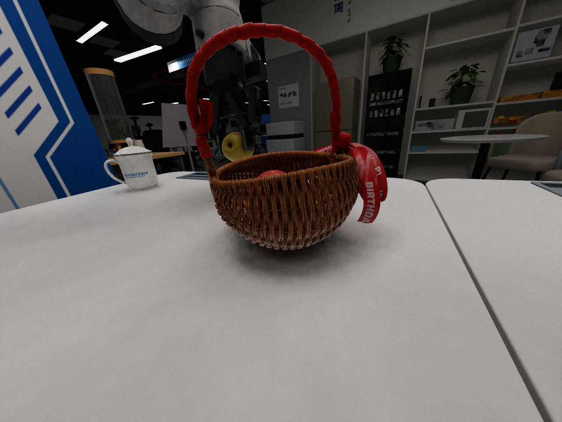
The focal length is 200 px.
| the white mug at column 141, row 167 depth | 54 centimetres |
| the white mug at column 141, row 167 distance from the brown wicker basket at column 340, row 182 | 57 centimetres |
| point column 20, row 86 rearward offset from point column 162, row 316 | 47 centimetres |
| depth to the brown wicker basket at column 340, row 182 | 18 centimetres |
